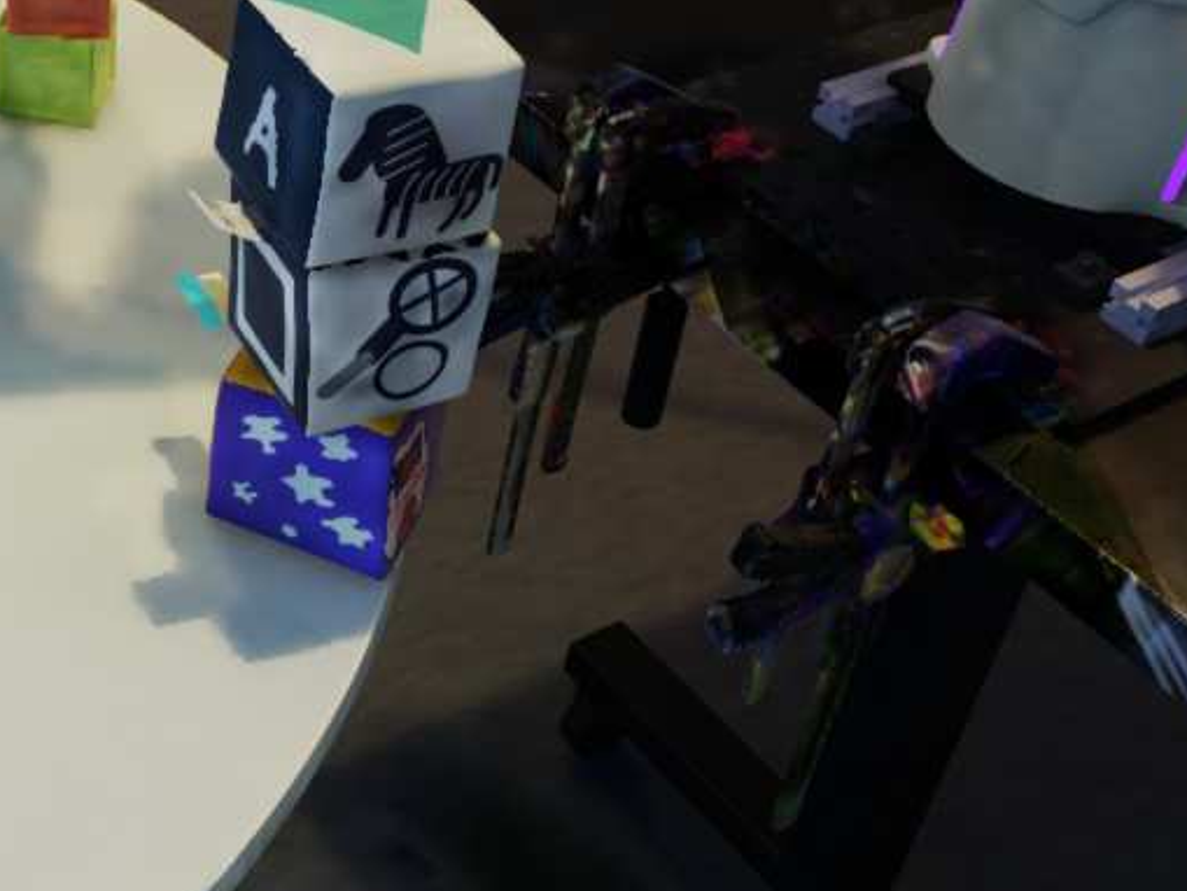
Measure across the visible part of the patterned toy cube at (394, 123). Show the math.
Real span ≈ 10.7 cm
Opposite edges: (226, 78), (505, 154)
Span in pixels = √((505 - 226)² + (154 - 78)²) = 289 px
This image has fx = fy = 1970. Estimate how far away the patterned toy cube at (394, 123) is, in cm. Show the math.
Depth = focal length × real span / span in pixels = 1970 × 10.7 / 289 = 72.9 cm
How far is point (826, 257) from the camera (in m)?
0.97
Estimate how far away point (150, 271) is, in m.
0.96
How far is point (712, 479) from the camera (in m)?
2.03
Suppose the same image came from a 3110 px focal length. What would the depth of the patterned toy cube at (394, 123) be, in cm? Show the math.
Depth = focal length × real span / span in pixels = 3110 × 10.7 / 289 = 115.1 cm
